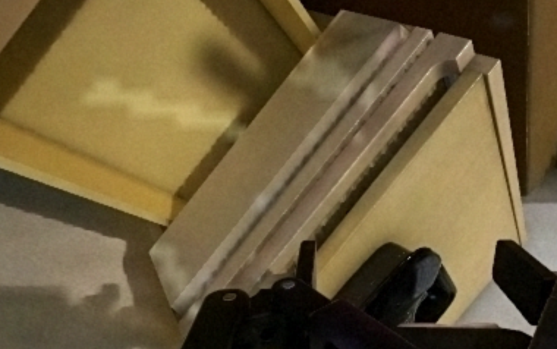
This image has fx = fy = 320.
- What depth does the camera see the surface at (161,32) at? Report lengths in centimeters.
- 46.1 cm
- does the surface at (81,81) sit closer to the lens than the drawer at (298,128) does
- no
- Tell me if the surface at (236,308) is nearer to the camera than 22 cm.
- yes
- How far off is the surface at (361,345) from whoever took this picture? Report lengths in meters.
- 0.070 m
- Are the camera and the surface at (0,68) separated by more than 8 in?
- yes
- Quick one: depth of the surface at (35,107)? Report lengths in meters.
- 0.442 m
